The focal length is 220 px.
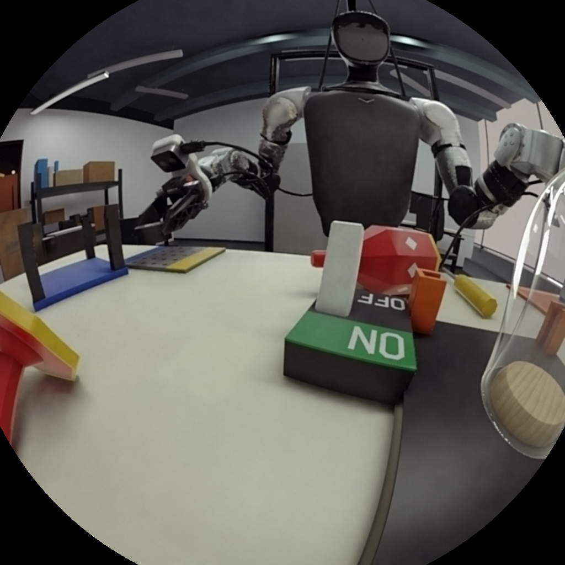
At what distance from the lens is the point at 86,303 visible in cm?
13.1

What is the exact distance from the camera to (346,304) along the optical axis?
3.73 inches

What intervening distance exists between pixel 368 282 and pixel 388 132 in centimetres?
27.6

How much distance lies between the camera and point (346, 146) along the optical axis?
0.291 metres

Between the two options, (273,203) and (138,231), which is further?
(273,203)

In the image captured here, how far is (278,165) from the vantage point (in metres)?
0.452

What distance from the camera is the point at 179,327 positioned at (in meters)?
0.116

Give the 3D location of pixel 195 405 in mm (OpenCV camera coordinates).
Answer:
(-32, 46, 68)

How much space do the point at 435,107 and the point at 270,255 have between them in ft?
1.293

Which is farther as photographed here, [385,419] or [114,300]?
[114,300]

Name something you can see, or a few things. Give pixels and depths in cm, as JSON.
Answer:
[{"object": "plate", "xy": [177, 257], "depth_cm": 24.3}, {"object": "blue stand", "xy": [76, 283], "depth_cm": 14.8}]

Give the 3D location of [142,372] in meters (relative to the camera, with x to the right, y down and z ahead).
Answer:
(-0.063, 0.041, 0.079)

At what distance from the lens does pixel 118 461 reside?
0.125 ft

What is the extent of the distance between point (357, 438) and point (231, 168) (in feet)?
1.341

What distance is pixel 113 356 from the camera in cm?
8.4

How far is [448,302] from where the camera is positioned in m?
0.154

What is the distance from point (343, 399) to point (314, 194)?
0.369m
